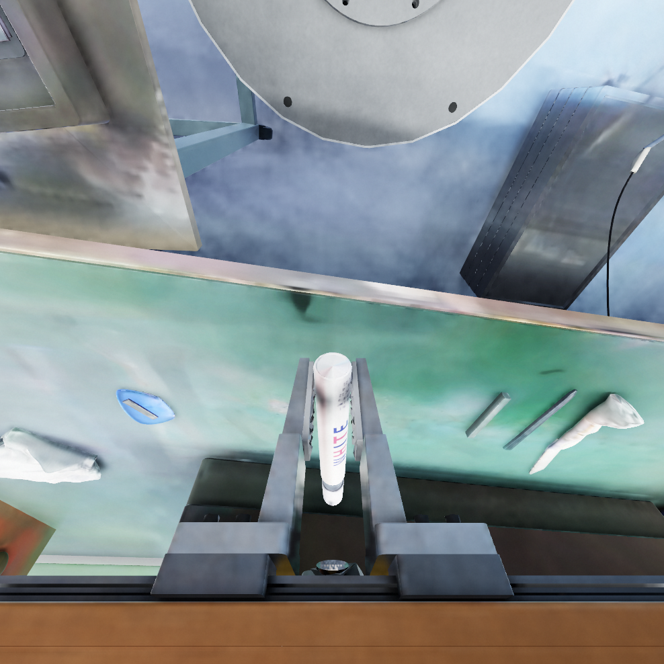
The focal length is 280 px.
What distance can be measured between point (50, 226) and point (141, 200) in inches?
4.46

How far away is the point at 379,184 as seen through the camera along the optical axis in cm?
78.0

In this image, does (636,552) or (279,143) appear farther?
(279,143)

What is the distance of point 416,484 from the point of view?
0.270 m

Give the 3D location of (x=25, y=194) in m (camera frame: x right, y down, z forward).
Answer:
(-0.312, -0.141, 0.282)

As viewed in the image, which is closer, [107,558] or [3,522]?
[3,522]

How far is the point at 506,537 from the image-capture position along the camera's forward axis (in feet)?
0.781

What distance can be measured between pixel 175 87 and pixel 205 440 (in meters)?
0.829

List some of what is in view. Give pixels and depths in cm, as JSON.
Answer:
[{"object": "grey metal stick", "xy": [531, 429], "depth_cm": 21.4}, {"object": "gray rectangular rod", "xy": [505, 396], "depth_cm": 18.5}, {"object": "blue plastic pick", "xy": [158, 405], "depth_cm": 19.3}, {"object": "white marker", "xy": [335, 435], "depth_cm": 13.8}, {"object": "crumpled white cloth", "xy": [82, 466], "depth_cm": 23.2}]

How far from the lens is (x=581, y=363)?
170mm

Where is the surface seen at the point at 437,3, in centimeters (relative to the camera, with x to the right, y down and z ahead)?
(13.5, -41.7, 34.3)

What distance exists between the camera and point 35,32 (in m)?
0.182

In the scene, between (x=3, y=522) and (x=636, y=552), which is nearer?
(x=636, y=552)

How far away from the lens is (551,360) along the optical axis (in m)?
0.169

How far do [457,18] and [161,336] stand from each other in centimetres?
52.2

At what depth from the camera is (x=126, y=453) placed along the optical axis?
0.794 ft

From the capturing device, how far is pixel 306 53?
0.372 metres

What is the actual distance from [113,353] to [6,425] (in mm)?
142
